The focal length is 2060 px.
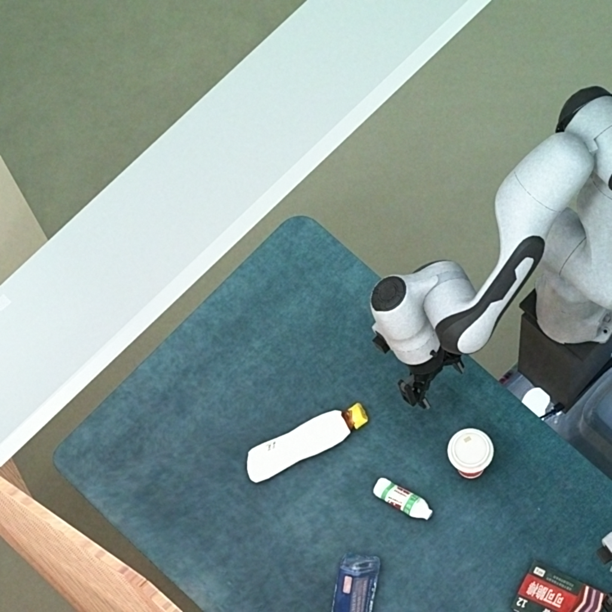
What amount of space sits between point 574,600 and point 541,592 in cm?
6.5

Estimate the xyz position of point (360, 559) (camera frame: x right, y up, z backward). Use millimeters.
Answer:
(105, -484, -3948)

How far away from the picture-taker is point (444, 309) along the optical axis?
11.698 ft

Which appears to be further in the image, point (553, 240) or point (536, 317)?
point (536, 317)

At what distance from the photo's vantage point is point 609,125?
11.451 ft

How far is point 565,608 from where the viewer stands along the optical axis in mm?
3931

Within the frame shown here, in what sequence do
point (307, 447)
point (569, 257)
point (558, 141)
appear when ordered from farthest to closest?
point (307, 447), point (569, 257), point (558, 141)

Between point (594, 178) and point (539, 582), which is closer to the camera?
point (594, 178)

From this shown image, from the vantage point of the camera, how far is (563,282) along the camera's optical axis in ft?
12.739

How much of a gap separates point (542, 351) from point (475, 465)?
0.407 m

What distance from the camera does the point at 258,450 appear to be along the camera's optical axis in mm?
4037

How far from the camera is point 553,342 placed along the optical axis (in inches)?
162.20

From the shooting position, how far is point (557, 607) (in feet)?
12.904

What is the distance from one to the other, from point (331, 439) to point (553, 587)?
1.680 ft

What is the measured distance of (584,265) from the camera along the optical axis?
147.35 inches

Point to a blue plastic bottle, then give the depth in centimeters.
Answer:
[350, 593], 392.6 centimeters

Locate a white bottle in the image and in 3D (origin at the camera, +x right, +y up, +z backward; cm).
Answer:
[311,431], at (1.0, -24.5, -403.8)

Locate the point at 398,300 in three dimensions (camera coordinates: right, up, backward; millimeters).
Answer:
(161, 10, -3568)

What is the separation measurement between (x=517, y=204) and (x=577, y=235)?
305 millimetres
